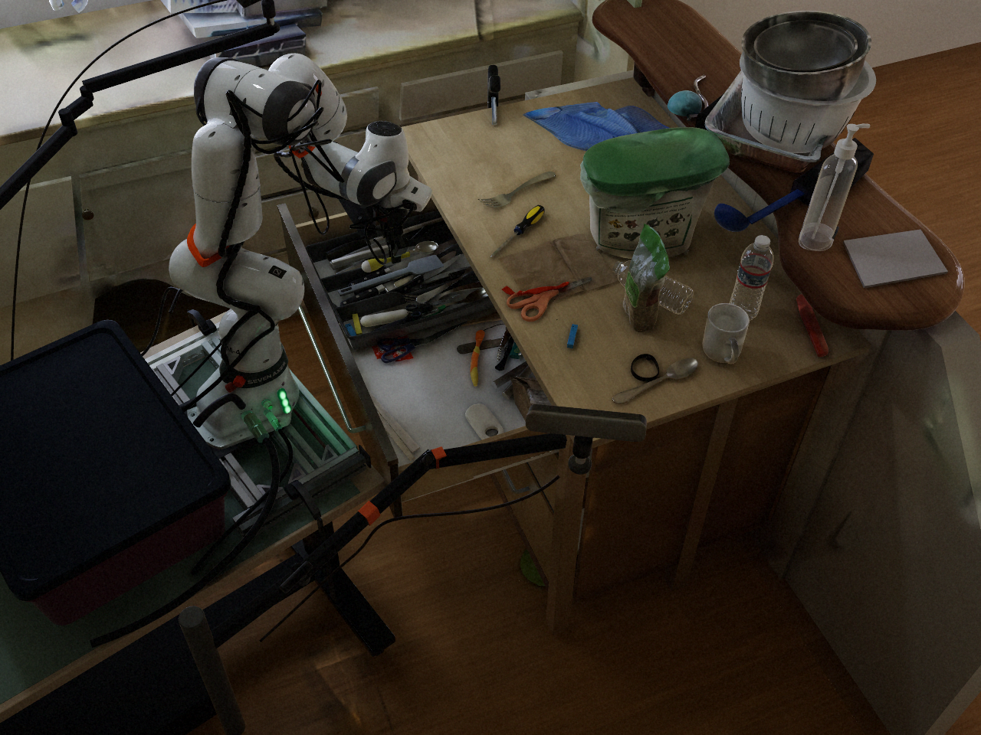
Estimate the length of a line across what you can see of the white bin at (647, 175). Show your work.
Actual size ≈ 25.7 cm
Edges: (589, 204), (711, 186)
Size in pixels = √((711 - 589)² + (204 - 186)²) = 123 px
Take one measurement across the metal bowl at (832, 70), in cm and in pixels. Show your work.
Actual size ≈ 24.9 cm
Edges: (741, 45), (864, 62)
Size in pixels = √((864 - 741)² + (62 - 45)²) = 124 px
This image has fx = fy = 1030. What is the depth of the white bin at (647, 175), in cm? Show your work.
Depth = focal length · actual size / size in pixels = 1030 · 25.7 / 123 = 215.2 cm
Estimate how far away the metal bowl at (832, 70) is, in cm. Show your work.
Depth = focal length · actual size / size in pixels = 1030 · 24.9 / 124 = 206.8 cm
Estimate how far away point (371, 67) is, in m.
2.82
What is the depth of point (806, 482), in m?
2.47
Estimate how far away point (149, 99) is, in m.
2.63
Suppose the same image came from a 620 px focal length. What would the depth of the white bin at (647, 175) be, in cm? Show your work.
Depth = focal length · actual size / size in pixels = 620 · 25.7 / 123 = 129.5 cm
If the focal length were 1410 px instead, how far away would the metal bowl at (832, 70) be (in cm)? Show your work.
Depth = focal length · actual size / size in pixels = 1410 · 24.9 / 124 = 283.1 cm
